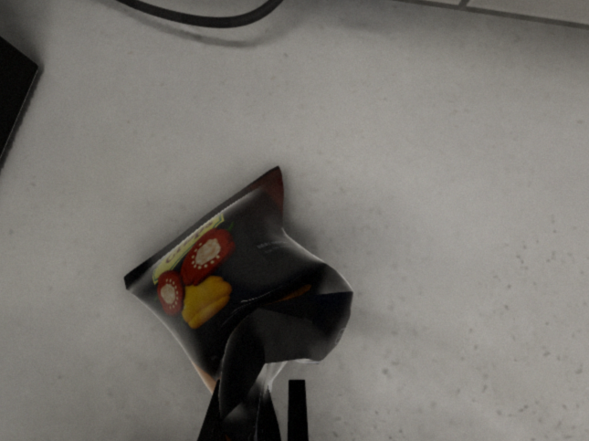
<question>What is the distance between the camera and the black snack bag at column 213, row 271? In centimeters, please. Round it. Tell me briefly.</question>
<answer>The black snack bag at column 213, row 271 sits 12cm from the camera.</answer>
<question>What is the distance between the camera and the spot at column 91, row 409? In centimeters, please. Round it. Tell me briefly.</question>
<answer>The spot at column 91, row 409 sits 17cm from the camera.</answer>
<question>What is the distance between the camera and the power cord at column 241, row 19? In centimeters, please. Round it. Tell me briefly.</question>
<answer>The power cord at column 241, row 19 sits 17cm from the camera.</answer>
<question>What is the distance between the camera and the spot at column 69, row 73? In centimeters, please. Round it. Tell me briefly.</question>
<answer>The spot at column 69, row 73 sits 22cm from the camera.</answer>
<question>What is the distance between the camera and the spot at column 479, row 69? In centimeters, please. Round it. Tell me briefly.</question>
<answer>The spot at column 479, row 69 sits 20cm from the camera.</answer>
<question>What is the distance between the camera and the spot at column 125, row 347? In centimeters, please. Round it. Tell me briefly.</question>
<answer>The spot at column 125, row 347 sits 17cm from the camera.</answer>
